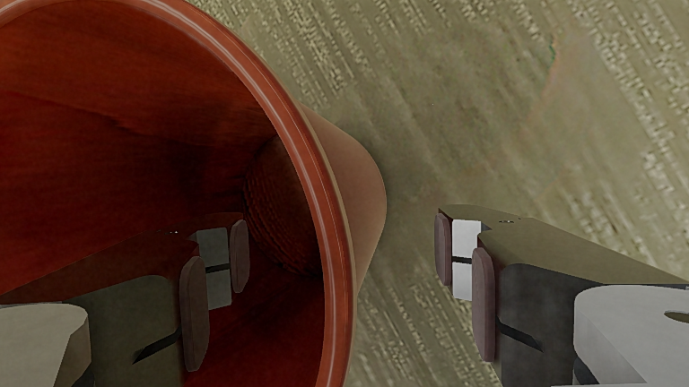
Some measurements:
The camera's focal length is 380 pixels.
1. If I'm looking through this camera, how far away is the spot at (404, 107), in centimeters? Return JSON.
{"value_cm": 43.8}
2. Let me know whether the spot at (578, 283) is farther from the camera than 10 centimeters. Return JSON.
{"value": false}
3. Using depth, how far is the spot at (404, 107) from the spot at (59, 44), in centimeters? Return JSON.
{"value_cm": 32.0}
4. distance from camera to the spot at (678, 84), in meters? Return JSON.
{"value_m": 0.358}
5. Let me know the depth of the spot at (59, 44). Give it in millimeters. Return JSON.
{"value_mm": 223}
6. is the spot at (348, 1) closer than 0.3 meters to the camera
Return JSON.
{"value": false}
